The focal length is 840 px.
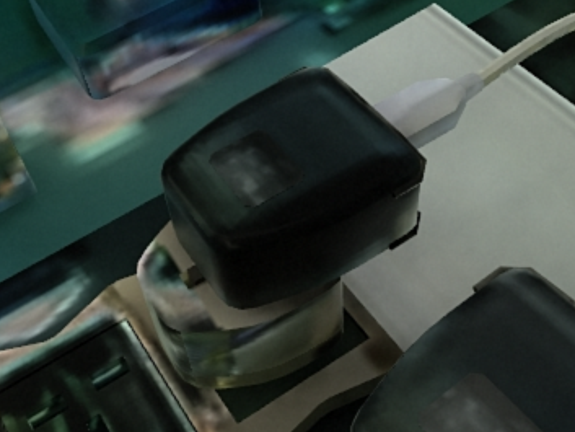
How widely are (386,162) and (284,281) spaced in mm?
34

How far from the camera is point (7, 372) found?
216mm

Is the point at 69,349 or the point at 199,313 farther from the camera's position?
the point at 69,349

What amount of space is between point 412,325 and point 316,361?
0.028 metres

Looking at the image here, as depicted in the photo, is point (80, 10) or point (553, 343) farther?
point (80, 10)

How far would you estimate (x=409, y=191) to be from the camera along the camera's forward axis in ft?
0.603

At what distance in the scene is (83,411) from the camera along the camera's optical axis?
0.209 metres

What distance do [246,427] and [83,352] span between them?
0.156ft

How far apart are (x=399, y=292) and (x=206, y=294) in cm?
6.1

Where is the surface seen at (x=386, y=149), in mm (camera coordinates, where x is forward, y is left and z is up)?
(184, -21, 15)

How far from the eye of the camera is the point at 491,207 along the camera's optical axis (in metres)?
0.246

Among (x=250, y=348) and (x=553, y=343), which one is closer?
(x=553, y=343)

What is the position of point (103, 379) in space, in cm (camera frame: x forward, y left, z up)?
(22.0, 4.8, -4.2)

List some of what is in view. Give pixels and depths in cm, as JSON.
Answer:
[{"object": "black power adapter", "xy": [254, 180], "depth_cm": 18.0}]

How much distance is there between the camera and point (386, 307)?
8.99 inches

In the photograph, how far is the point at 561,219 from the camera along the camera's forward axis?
242mm

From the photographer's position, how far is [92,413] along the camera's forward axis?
0.209 m

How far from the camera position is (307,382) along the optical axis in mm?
211
